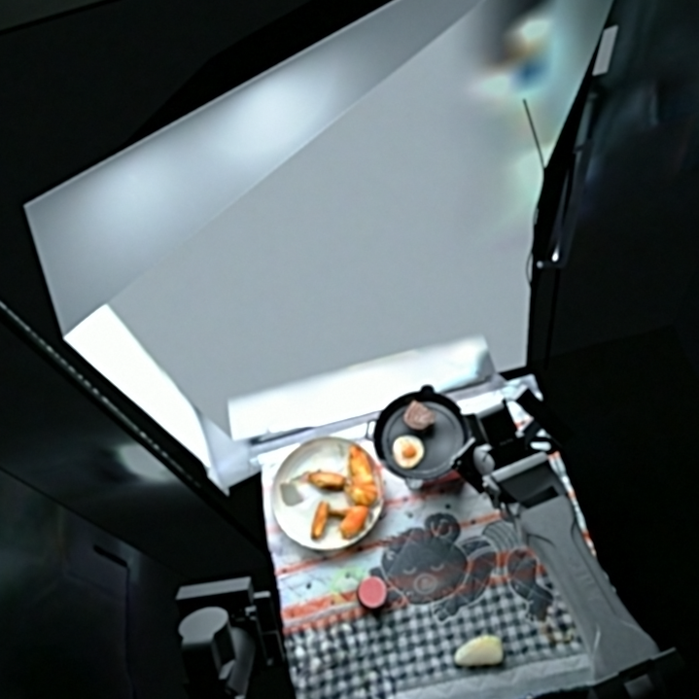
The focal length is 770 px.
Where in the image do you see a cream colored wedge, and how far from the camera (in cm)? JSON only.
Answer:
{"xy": [484, 646], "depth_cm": 118.0}

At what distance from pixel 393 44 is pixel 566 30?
0.736 ft

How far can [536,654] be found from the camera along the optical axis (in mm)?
1180

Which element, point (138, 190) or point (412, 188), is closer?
point (138, 190)

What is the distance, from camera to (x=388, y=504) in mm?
1316

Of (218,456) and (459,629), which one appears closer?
(459,629)

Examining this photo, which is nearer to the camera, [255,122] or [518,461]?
[255,122]

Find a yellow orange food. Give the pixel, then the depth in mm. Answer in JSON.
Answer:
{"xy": [363, 473], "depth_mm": 1317}

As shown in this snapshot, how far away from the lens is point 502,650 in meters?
1.18

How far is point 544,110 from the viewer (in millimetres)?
967

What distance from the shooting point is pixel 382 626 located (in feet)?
4.04

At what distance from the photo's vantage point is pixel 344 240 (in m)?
1.12

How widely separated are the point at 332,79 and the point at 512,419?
468mm

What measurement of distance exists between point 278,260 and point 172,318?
207 millimetres

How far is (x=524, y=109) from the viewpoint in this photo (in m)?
0.96

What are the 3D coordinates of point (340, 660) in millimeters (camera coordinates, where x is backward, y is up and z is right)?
(-1219, -478, -14)

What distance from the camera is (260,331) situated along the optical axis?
1.29 meters

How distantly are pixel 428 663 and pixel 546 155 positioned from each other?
0.77 m

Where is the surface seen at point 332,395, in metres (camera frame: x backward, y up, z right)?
(-1.447, -0.085, -0.031)

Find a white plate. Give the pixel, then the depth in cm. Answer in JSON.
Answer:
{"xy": [292, 483], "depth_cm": 135.1}
